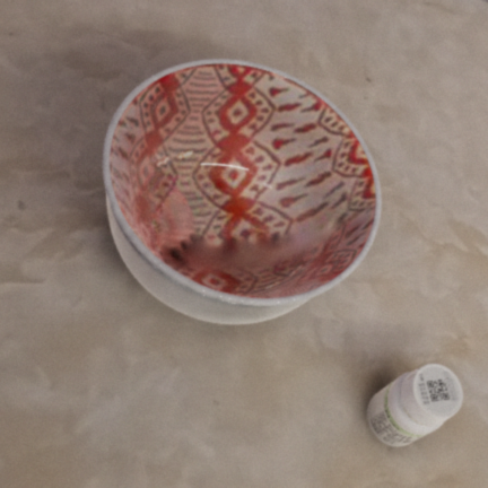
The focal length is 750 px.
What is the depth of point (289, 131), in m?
0.37
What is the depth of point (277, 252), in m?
0.37
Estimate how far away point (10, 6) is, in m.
0.41
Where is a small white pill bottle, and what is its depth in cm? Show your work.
Position in the image: (383, 410)
Edges: (383, 388), (415, 440)
Apparent size = √((415 − 383)² + (440 − 388)²) = 61 px
Physical size ≈ 2.8 cm
Distance from the camera = focal length × physical size ÷ apparent size = 750 × 2.8 ÷ 61 = 34.4 cm
